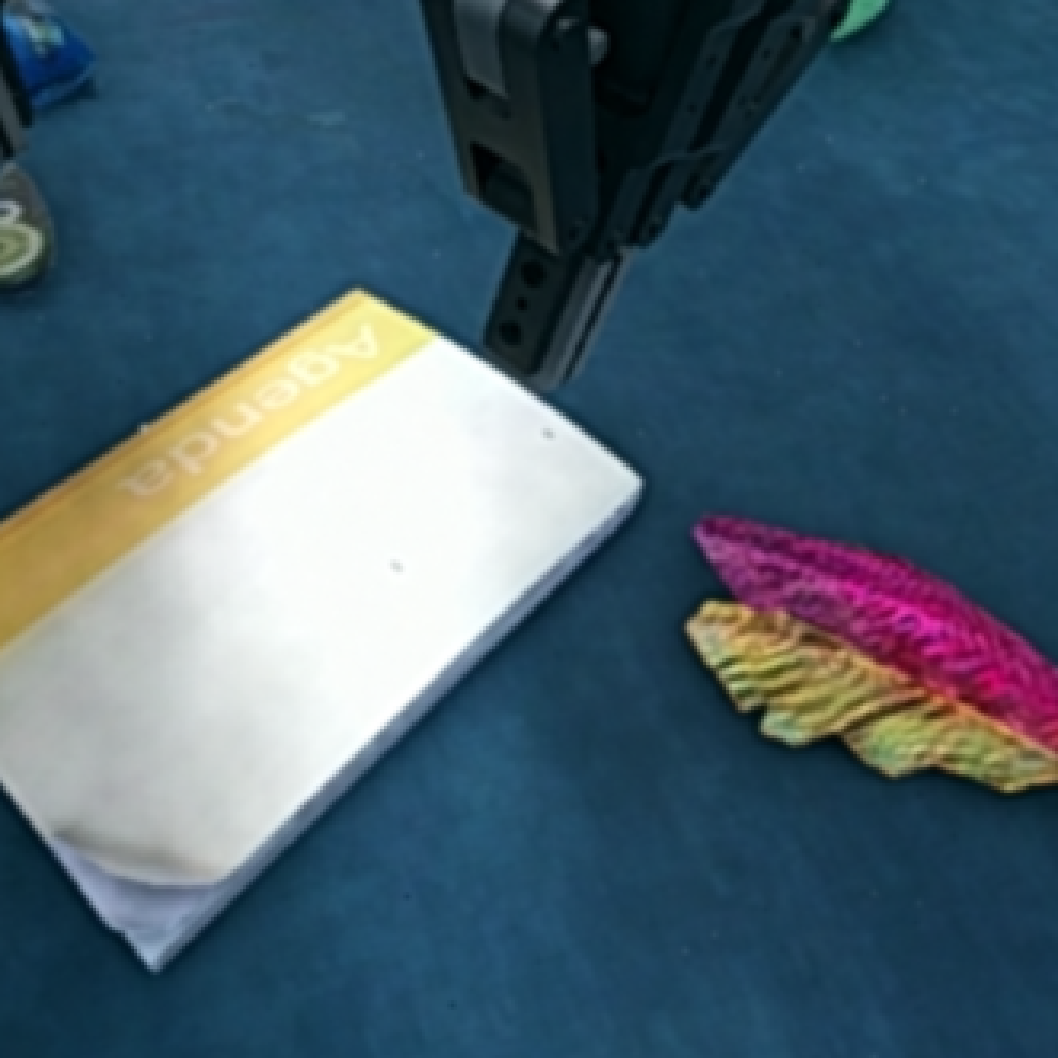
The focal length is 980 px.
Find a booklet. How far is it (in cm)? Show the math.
Pixel: (196, 621)
Edges: (10, 795), (469, 353)
Apparent size = √((469 − 10)² + (795 − 353)²) = 637 px
Real size ≈ 20.9 cm
Depth = focal length × real size / apparent size = 980 × 20.9 / 637 = 32.2 cm
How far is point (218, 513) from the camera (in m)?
0.320
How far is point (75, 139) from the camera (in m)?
0.477
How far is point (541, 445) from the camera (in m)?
0.337
